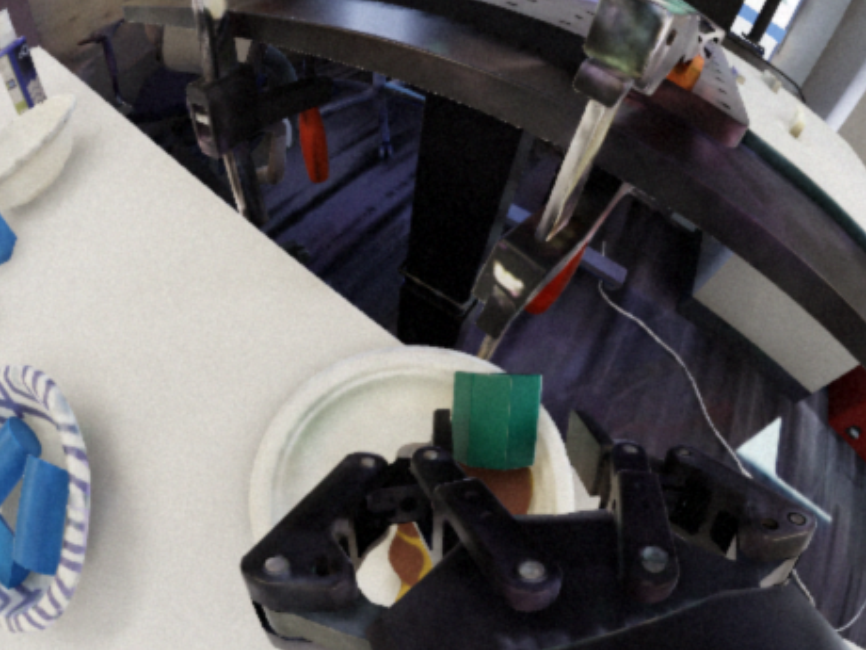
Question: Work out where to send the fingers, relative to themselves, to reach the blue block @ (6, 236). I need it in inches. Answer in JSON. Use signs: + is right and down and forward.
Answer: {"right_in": -16.6, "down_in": -4.4, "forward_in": 2.0}

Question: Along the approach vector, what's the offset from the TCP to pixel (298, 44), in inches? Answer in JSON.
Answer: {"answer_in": 0.3}

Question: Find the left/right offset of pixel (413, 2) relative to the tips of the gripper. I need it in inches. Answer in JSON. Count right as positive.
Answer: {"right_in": -1.7}

